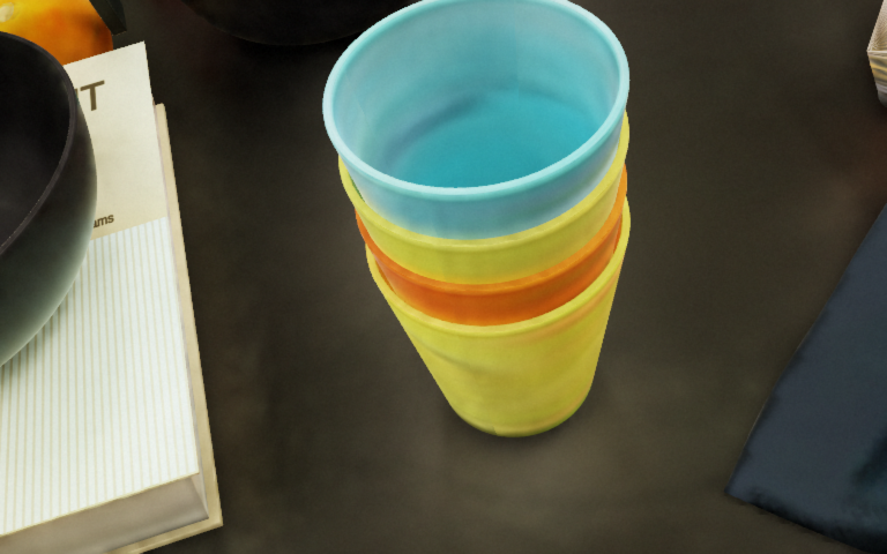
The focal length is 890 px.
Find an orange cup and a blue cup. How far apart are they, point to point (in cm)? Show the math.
Orange cup: at (468, 311), depth ≈ 23.9 cm
Blue cup: at (438, 164), depth ≈ 28.0 cm
Offset in the image plane ≈ 4.5 cm
Depth offset = 28.0 - 23.9 = 4.1 cm
Straight-line distance = sqrt(offset in the image plane^2 + depth offset^2) = sqrt(4.5^2 + 4.1^2) = 6.1 cm
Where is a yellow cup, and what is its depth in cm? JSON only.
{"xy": [459, 264], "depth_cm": 22.2}
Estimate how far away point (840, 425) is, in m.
0.293
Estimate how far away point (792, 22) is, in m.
0.431
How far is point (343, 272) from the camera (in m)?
0.374
